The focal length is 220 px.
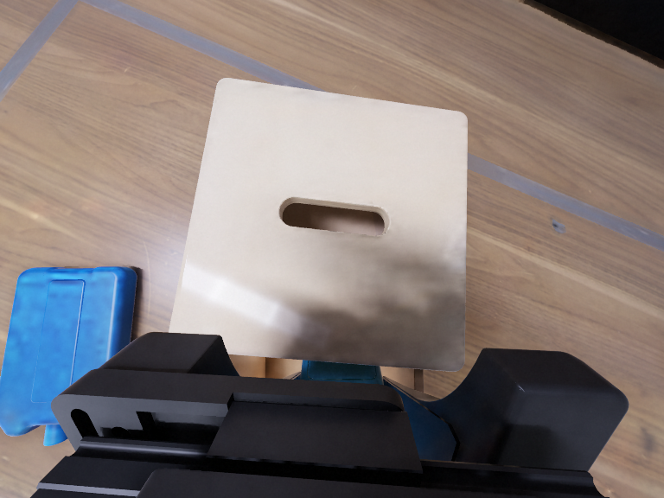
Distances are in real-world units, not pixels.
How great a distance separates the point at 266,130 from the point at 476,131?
26.2cm

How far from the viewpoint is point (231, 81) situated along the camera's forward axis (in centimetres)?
12.3

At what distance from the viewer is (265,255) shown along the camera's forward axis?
0.111 metres

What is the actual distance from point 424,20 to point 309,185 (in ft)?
1.074

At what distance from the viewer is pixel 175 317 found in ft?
0.343

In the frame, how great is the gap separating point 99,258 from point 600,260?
535 millimetres

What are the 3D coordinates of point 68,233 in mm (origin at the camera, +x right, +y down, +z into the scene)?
(-259, -15, 212)

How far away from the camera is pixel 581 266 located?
24.4 cm

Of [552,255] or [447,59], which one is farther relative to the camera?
[447,59]

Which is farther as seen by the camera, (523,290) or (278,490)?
(523,290)

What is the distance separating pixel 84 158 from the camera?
0.731ft

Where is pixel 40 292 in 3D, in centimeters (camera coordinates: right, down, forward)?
(-25.0, 3.7, 18.5)

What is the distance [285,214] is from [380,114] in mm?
126

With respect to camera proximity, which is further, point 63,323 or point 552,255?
point 552,255

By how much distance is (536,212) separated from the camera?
0.817ft

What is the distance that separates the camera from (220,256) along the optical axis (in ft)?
0.360

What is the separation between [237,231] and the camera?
11.2 centimetres
